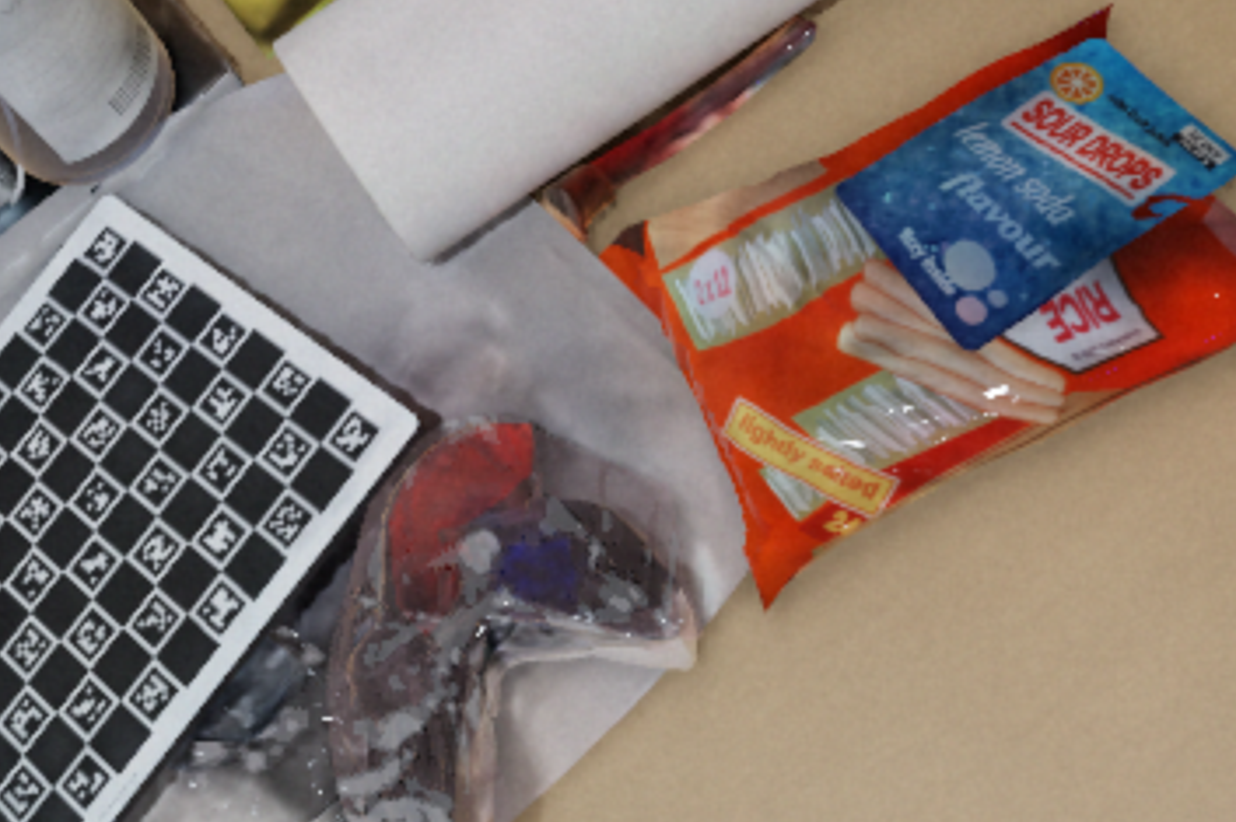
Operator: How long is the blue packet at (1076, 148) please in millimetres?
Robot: 119 millimetres.
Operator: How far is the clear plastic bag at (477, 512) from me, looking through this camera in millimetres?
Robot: 737 millimetres.
